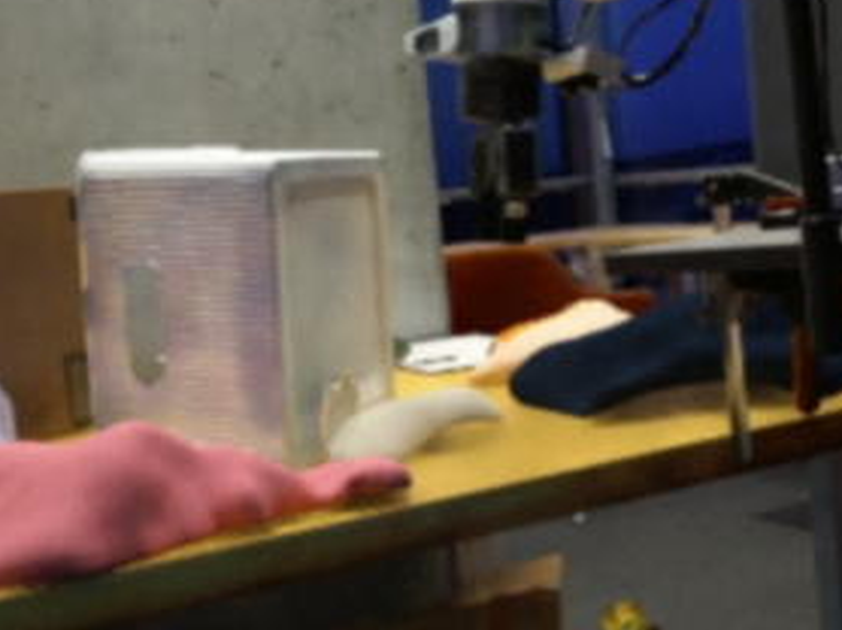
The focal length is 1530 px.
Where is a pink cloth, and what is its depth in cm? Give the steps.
Location: (92, 525)
Endpoints: (138, 421), (161, 554)
Span in pixels = sqrt((161 - 138)**2 + (554 - 421)**2) = 135 px
True span ~ 9.5 cm
Distance from the camera = focal length * true span / span in pixels = 1530 * 9.5 / 135 = 107.7 cm
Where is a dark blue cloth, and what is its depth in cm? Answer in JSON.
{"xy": [652, 352], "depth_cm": 145.5}
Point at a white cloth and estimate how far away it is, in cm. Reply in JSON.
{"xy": [407, 425], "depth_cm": 133.8}
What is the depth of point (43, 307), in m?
1.606
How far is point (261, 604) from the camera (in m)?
2.045
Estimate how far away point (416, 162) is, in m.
2.160
